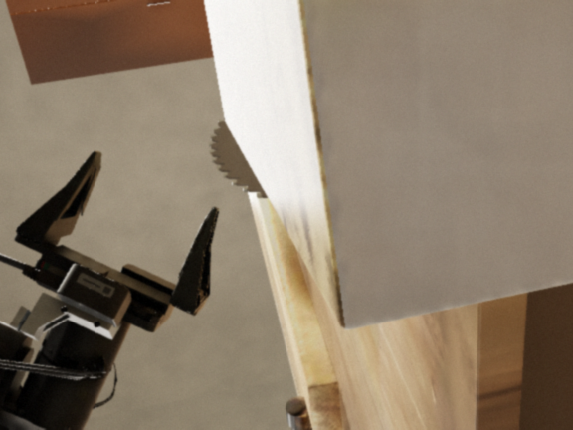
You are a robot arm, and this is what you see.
Along the camera's viewing axis, point (473, 135) is 10.2 centimeters out.
Between point (95, 174) and point (407, 30), the one that comes first in depth is point (407, 30).
Point (41, 241) is at a depth of 57.0 centimeters.
Straight-line distance, point (419, 288) to point (41, 241): 50.3 centimeters.
As the crow flies, point (471, 213) to point (473, 135) is 1.1 centimeters.
In camera coordinates, point (471, 213) has a depth of 10.6 centimeters.
